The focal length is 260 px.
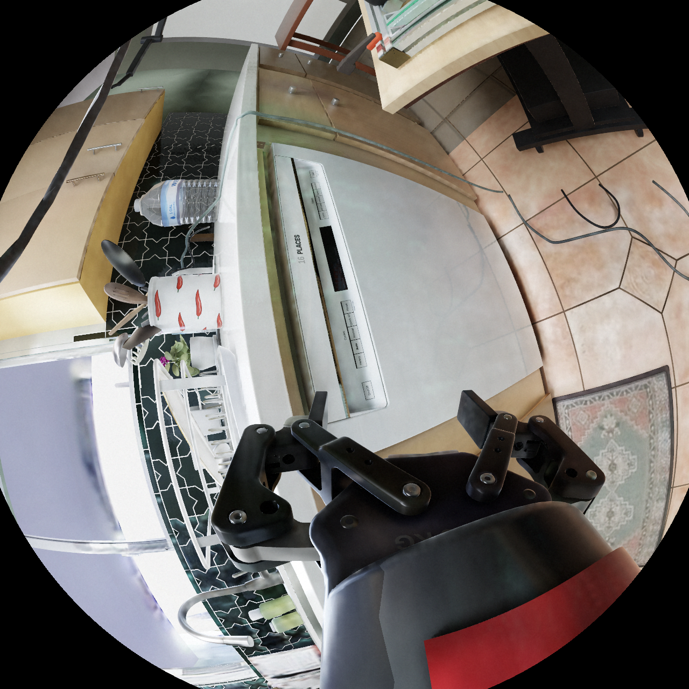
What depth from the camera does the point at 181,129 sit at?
0.986 meters

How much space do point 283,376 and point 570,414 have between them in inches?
38.48

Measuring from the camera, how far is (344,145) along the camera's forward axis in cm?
53.3

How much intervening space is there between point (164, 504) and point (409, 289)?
95.4cm

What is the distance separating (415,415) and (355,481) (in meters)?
0.308

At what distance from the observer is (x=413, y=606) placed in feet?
0.076

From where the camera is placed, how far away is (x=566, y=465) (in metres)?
0.066

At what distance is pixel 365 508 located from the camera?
2.57 inches

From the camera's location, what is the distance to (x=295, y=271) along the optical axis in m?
0.335

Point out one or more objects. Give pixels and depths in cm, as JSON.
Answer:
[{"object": "metal dish drying rack", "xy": [211, 379], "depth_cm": 34.4}, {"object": "utensil crock", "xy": [180, 305], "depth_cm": 46.6}]

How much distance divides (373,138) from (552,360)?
0.954 m

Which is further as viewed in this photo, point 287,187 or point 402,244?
point 402,244

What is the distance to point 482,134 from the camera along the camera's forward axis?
75.7 cm

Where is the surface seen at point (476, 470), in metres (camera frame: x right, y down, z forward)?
(0.043, 0.041, 0.070)

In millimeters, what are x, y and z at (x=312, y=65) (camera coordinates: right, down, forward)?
(-157, -1368, 713)

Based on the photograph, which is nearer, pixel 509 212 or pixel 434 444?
pixel 434 444

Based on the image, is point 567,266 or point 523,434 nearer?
point 523,434

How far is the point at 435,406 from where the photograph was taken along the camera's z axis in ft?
1.260
